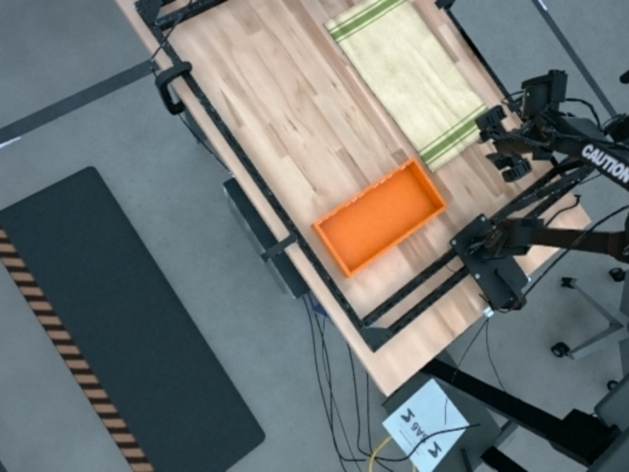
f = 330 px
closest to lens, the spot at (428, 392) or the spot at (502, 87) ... spot at (502, 87)
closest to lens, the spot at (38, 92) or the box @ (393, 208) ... box @ (393, 208)
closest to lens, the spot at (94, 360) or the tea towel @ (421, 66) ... tea towel @ (421, 66)
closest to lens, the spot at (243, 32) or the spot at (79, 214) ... spot at (243, 32)
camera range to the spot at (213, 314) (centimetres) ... 151
